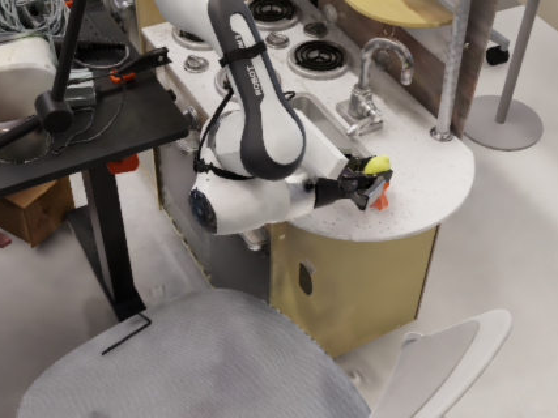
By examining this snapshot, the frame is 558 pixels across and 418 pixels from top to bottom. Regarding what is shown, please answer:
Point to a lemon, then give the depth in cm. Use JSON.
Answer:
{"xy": [378, 161], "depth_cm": 131.5}

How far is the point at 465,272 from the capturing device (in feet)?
6.577

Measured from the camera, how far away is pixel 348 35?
5.681 ft

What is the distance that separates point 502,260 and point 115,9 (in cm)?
113.6

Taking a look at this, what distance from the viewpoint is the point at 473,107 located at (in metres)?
2.462

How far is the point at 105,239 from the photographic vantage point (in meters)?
1.703

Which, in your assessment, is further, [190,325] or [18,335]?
[18,335]

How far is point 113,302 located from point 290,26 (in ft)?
2.455

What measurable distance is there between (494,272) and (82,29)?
1162 millimetres

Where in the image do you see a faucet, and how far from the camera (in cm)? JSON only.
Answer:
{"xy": [363, 80], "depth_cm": 145.5}

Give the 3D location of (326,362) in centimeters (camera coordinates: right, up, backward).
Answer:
(7.4, -24.0, -125.2)

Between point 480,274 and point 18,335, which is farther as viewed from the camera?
point 480,274

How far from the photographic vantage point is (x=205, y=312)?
1326mm

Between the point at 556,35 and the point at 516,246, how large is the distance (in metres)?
1.057

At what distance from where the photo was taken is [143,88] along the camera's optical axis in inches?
52.94

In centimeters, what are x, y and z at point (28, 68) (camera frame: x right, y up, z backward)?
(-34.9, 19.5, -111.7)

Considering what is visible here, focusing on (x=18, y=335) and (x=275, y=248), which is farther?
(x=18, y=335)

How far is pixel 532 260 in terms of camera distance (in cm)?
203.8

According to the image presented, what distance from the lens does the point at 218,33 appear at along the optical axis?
104.4cm

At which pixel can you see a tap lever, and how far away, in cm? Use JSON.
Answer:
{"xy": [370, 116], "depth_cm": 146.7}
